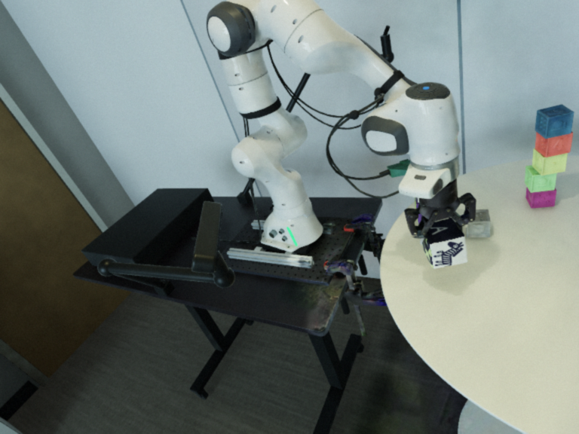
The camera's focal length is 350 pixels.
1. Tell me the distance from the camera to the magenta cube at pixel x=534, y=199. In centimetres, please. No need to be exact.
95 centimeters.
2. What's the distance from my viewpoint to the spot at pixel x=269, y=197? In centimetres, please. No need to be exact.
The spot at pixel x=269, y=197 sits about 155 centimeters away.
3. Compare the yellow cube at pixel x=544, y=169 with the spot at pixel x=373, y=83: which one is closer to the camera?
The spot at pixel x=373, y=83 is closest.
